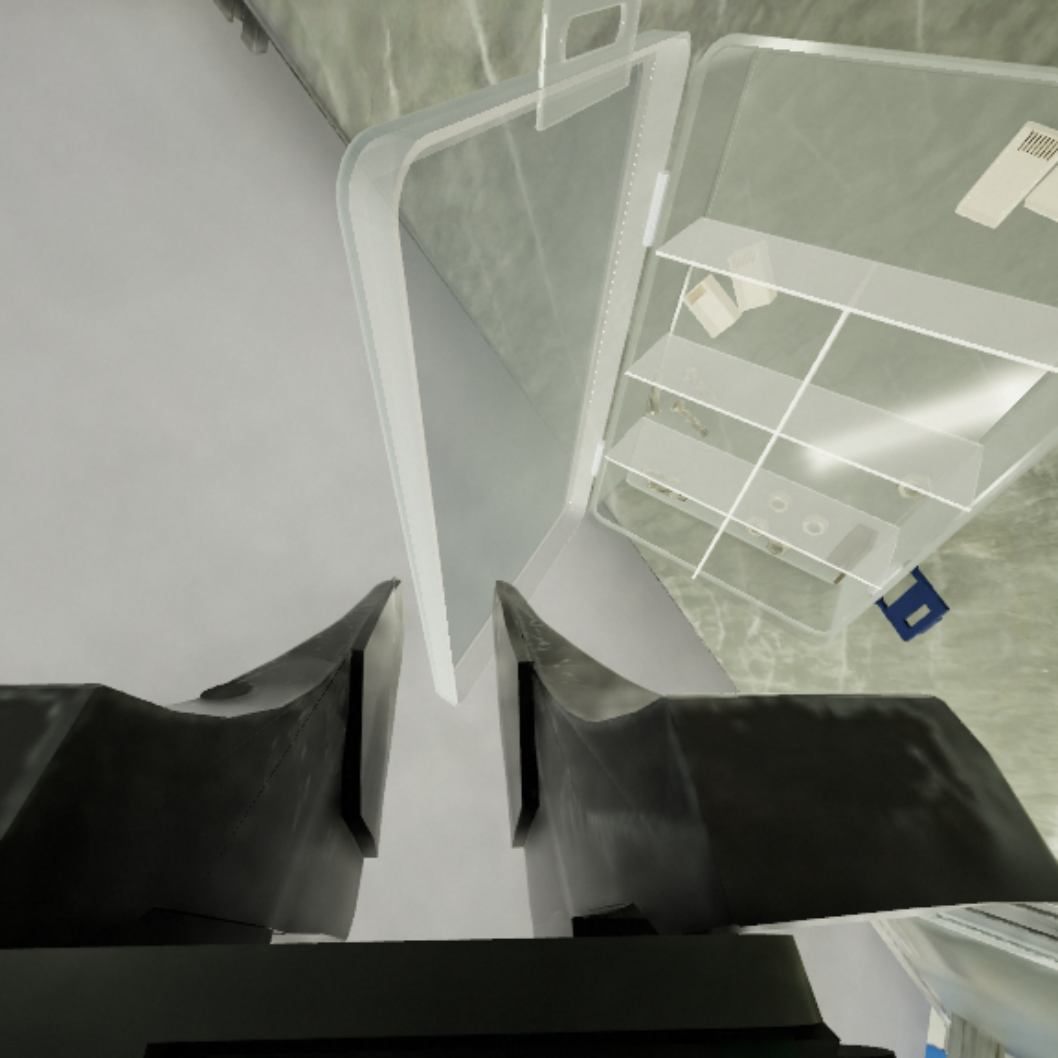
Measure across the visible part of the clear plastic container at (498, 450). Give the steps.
Real span: about 23.9 cm
Opposite edges: (751, 35), (839, 633)
Span in pixels = sqrt((839 - 751)^2 + (633 - 35)^2) = 604 px
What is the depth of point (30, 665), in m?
0.197
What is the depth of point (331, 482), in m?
0.273
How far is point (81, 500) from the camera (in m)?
0.216
